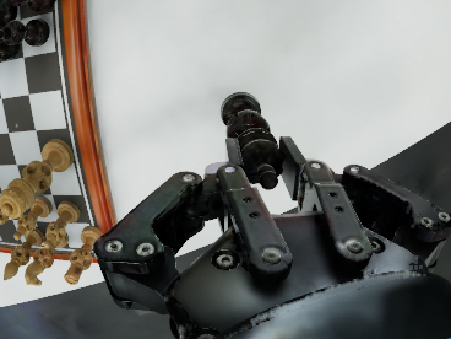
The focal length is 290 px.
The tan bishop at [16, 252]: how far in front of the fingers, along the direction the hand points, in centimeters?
3.9 cm more.

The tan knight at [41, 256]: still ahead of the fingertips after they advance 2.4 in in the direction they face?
No

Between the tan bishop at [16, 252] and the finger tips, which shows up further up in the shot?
The finger tips are further up in the shot.

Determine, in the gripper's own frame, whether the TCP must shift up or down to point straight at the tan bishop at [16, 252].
You'd move down.

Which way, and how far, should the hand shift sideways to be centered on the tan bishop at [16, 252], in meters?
My estimate is 0.250 m to the left.

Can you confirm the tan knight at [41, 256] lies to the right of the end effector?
No

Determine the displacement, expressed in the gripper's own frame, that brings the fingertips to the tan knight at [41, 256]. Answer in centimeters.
Move the gripper 21.2 cm to the left, 14.3 cm down and 3.7 cm forward.

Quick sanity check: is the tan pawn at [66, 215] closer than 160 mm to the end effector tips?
No

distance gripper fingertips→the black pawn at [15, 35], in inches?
roughly 8.4 in

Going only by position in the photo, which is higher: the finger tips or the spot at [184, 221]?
The finger tips are higher in the photo.

